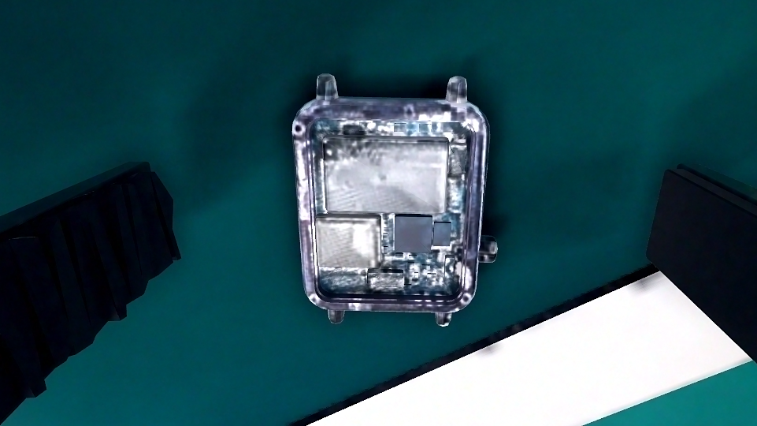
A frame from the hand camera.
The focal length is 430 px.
Along the camera's viewing axis, the surface at (268, 386) is 11.9 centimeters out.
Taken left-right from the claw, the surface at (268, 386) is located 3.9 centimeters left.
The TCP must translate sideways to align with the surface at (654, 128), by 5.3 centimeters right.
The approach-axis offset between the TCP and the surface at (654, 128) is 1.4 centimeters.
Getting the TCP in line with the surface at (261, 35) takes 3.0 centimeters left and 3.3 centimeters up.
